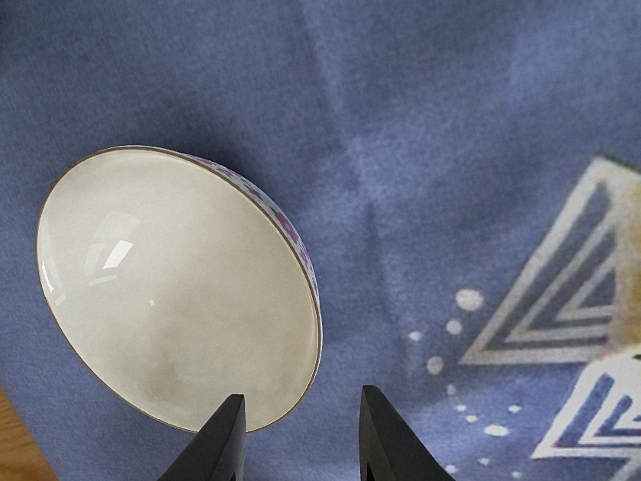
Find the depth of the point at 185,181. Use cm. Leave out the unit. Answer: 15.6
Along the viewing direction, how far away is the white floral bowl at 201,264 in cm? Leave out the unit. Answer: 17.6
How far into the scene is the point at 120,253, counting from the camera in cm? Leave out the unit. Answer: 17.2
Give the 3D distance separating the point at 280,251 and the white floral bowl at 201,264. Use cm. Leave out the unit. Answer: 3.4
